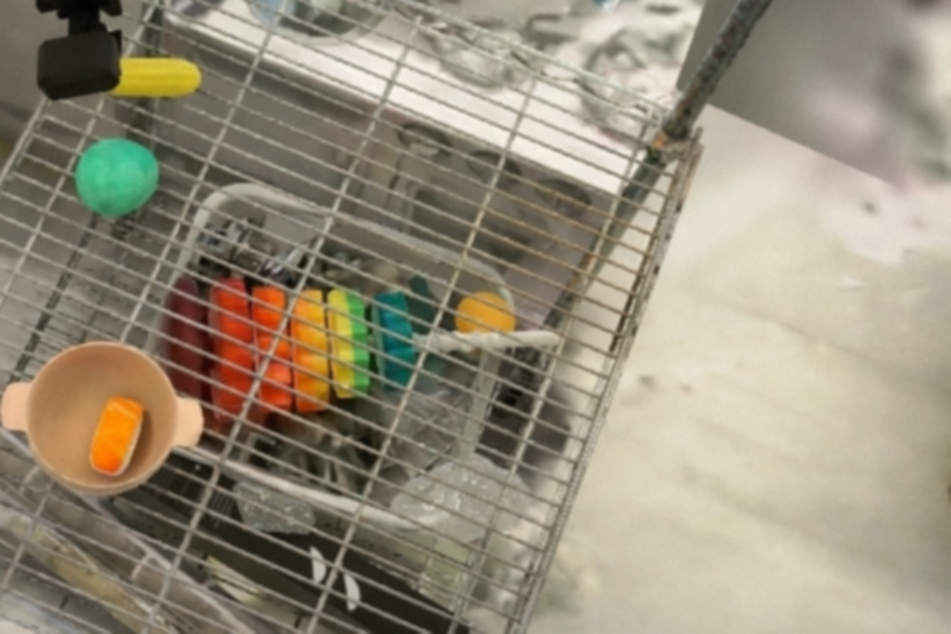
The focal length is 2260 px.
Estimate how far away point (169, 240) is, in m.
1.89
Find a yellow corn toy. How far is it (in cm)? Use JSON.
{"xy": [152, 71], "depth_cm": 192.6}
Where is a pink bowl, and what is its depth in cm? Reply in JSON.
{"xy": [99, 368], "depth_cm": 180.9}
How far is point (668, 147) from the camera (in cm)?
198.1
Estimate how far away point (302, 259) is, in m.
2.41
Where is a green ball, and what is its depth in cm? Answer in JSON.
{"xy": [106, 168], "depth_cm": 184.5}
